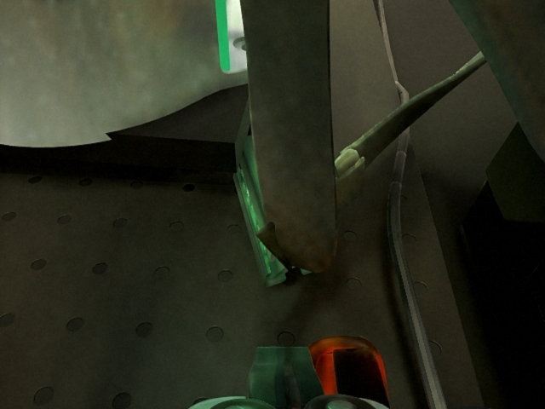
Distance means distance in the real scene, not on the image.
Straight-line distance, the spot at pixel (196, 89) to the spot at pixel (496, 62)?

14.3 cm

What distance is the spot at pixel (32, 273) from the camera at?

17.3 cm

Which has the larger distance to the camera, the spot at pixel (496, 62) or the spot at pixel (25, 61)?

The spot at pixel (25, 61)

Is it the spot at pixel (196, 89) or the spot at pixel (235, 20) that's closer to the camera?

The spot at pixel (196, 89)

